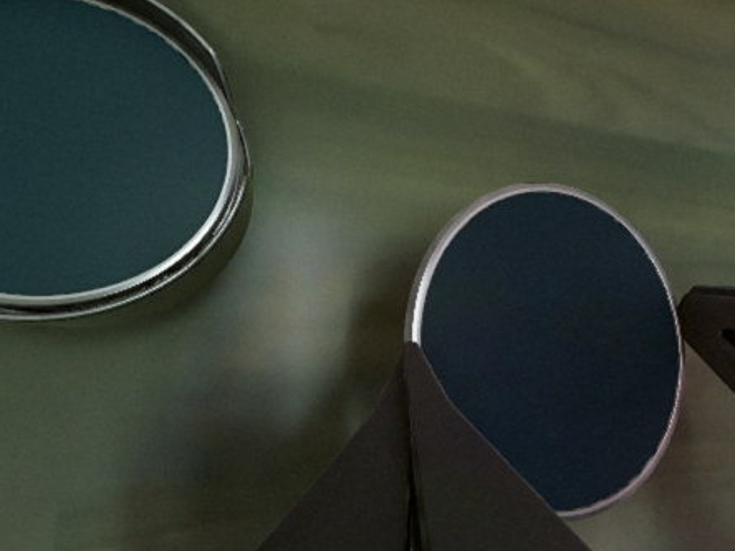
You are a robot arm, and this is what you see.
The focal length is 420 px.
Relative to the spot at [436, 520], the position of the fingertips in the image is higher.
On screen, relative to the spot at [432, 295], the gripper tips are lower.
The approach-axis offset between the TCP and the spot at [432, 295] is 1.4 centimetres.
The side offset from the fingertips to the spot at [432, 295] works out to 0.7 centimetres to the right.
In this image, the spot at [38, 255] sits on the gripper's left.
